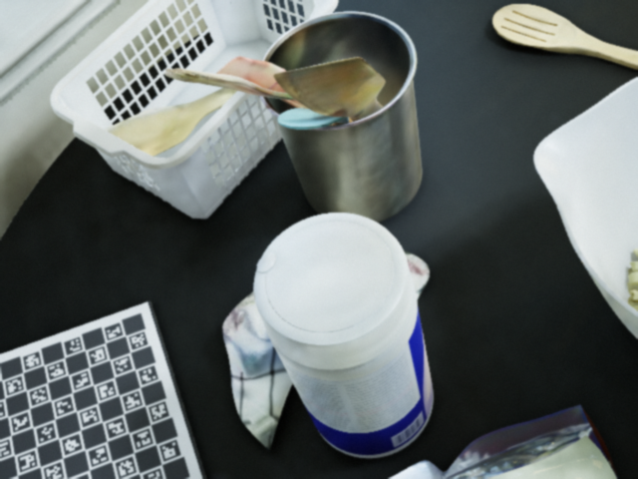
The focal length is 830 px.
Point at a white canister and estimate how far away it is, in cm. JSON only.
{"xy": [397, 399], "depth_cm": 61.0}
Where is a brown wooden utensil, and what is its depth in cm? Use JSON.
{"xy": [324, 89], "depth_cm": 61.4}
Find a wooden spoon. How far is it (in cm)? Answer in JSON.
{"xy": [520, 22], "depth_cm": 93.1}
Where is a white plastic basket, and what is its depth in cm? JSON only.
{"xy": [230, 160], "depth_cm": 85.1}
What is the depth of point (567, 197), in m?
0.630
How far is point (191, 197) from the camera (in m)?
0.831
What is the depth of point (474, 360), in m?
0.722
